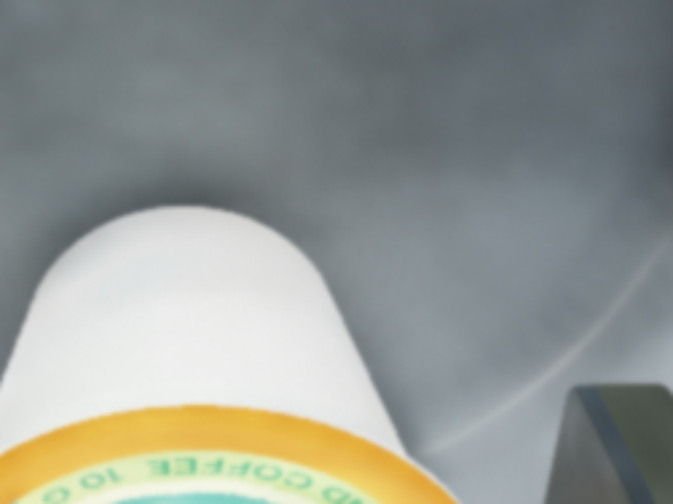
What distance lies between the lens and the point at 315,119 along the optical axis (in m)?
0.125

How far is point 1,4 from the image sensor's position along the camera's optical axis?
11.4cm

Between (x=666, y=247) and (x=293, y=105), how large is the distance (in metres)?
0.043

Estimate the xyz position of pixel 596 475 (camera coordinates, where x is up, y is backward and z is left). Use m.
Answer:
(-0.015, -0.089, -0.018)

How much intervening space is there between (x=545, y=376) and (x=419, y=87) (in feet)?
0.128

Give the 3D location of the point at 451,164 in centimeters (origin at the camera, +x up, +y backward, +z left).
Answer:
(0.9, -13.0, -1.2)

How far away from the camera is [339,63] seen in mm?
122

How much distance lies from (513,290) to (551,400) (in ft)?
0.044

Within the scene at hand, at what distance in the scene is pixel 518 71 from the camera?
0.125 m

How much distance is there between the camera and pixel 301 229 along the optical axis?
0.434ft

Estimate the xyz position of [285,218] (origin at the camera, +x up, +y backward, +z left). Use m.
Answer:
(0.004, -0.131, 0.006)

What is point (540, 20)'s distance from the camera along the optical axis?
0.403 feet

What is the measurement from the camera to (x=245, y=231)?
0.411ft

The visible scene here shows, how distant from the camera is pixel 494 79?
12.6 centimetres

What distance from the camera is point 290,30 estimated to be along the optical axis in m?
0.120

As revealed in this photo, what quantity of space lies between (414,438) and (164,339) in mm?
54
